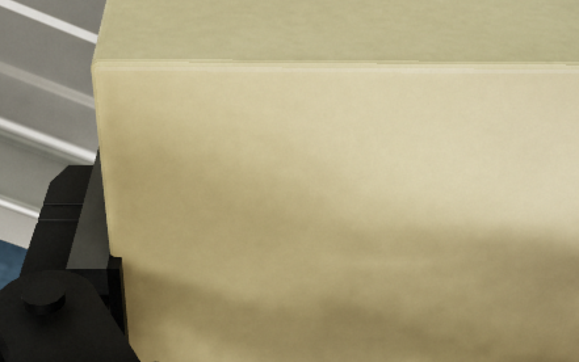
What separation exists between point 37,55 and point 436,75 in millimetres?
142

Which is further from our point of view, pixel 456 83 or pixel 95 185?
pixel 95 185

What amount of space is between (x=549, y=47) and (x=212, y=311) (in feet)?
0.17

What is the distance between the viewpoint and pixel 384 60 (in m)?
0.11

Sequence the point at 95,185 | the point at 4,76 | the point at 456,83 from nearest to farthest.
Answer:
1. the point at 456,83
2. the point at 95,185
3. the point at 4,76

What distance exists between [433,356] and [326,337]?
0.01 m

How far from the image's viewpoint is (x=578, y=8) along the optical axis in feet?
0.42

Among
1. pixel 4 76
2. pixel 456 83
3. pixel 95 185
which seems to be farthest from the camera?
pixel 4 76

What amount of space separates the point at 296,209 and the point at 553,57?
0.114 feet

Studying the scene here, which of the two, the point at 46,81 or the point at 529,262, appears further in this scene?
the point at 46,81

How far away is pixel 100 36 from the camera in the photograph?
11.6cm

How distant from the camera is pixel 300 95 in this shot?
11.3cm

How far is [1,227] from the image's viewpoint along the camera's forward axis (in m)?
0.24

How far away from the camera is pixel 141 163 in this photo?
117mm

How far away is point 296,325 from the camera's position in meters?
0.13

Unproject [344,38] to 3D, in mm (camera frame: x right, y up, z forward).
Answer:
(6, 17, 117)

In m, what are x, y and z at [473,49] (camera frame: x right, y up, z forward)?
(0.021, 0.015, 0.115)

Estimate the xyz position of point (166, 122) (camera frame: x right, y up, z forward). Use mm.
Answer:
(-14, 7, 114)

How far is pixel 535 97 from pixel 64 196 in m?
0.07

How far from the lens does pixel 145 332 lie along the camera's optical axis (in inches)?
5.18

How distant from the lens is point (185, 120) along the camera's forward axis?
4.48 inches
